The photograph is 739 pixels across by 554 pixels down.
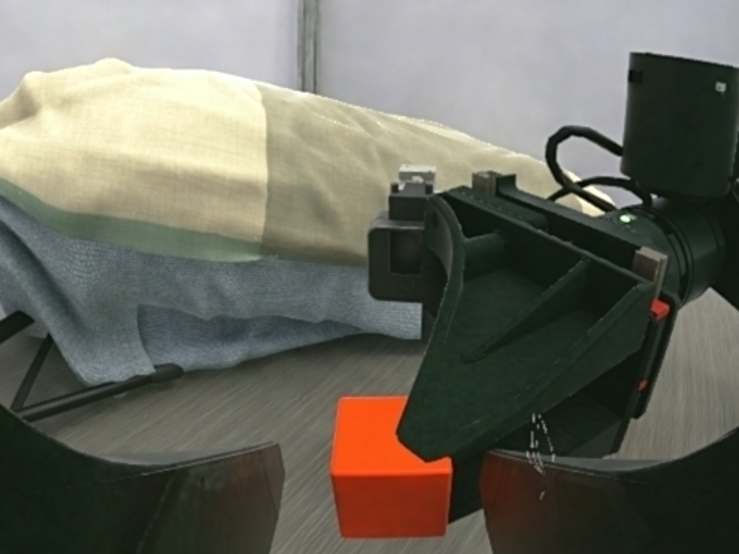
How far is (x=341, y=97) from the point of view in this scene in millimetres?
806

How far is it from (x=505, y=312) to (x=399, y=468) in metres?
0.066

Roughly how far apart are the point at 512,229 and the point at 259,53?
684mm

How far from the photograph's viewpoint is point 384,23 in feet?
2.333

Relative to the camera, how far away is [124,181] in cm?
25.0

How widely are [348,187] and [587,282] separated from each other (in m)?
0.234

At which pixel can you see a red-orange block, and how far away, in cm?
(403, 495), 9.9 cm

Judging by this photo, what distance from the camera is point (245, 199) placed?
0.979ft

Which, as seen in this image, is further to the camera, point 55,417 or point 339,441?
point 55,417

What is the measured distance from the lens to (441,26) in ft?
2.182

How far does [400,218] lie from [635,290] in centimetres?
13.5

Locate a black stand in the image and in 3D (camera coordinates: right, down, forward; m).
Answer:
(115, 388), at (-0.198, 0.089, 0.347)

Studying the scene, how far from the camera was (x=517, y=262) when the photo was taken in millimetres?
166

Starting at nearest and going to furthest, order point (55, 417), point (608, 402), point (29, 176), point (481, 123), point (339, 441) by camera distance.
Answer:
point (339, 441) < point (608, 402) < point (29, 176) < point (55, 417) < point (481, 123)

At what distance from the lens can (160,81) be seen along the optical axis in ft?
0.929

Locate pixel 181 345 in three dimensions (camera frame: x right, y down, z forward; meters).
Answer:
(-0.158, 0.058, 0.393)

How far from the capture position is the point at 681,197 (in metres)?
0.189

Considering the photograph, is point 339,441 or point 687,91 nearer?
point 339,441

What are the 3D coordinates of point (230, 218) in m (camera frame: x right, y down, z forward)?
(-0.086, -0.036, 0.297)
